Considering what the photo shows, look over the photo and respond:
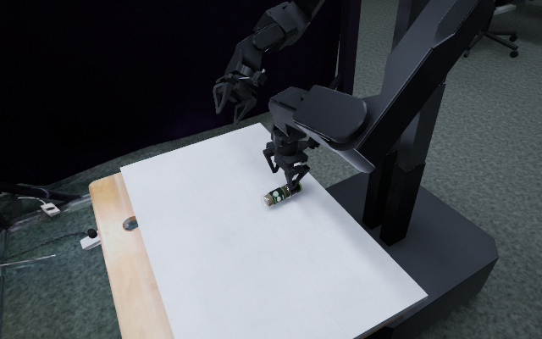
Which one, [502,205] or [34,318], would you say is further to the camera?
[502,205]

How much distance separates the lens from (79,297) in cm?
150.3

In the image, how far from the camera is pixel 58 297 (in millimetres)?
1508

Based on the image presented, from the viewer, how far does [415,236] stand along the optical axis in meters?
1.357

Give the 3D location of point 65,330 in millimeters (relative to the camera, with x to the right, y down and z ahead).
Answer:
(-775, 606, 1396)

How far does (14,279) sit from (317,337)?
1.476m

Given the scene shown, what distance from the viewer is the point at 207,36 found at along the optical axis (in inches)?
73.66

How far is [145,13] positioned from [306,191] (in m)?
1.188

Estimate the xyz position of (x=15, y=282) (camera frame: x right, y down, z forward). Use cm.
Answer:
(-108.6, 48.1, 157.3)

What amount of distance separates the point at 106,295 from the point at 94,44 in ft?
3.560

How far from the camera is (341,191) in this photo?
5.108ft

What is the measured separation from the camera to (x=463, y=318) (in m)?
1.352

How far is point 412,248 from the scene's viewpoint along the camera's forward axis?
1.314m

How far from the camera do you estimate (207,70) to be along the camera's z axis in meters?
1.980

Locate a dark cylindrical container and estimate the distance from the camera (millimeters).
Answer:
(268,202), 978 millimeters

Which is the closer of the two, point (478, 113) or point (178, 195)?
point (178, 195)

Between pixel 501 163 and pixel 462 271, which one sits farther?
pixel 501 163

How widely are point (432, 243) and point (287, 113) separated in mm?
858
